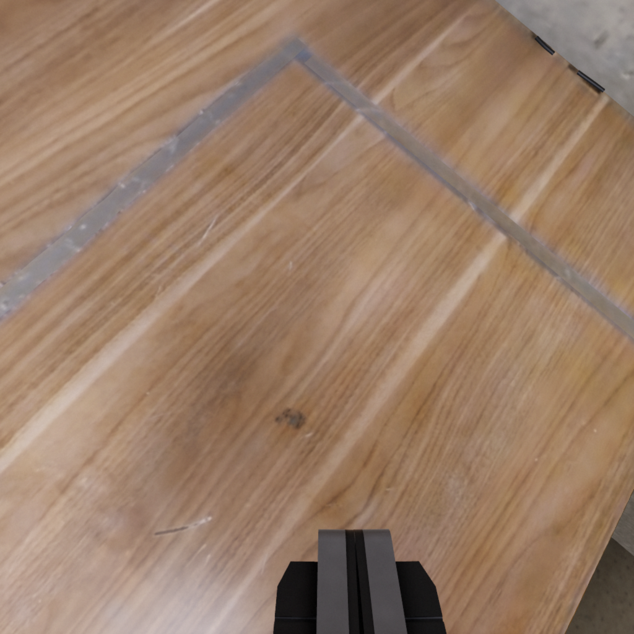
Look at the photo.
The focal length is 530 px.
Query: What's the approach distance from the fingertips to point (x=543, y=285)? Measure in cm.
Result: about 38.1cm
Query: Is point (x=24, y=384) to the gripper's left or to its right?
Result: left
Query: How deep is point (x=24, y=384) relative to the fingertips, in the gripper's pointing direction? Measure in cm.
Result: about 23.7cm
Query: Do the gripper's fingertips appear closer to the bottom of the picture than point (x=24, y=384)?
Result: yes
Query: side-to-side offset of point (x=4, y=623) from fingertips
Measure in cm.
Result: 19.9cm to the left
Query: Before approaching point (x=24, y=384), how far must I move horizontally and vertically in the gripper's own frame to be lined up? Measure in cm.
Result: 20.8cm to the left; 12.3cm down
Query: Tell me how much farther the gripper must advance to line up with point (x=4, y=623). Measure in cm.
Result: about 13.4cm
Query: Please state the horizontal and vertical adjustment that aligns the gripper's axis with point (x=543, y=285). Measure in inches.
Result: 7.9in to the right; 4.5in down
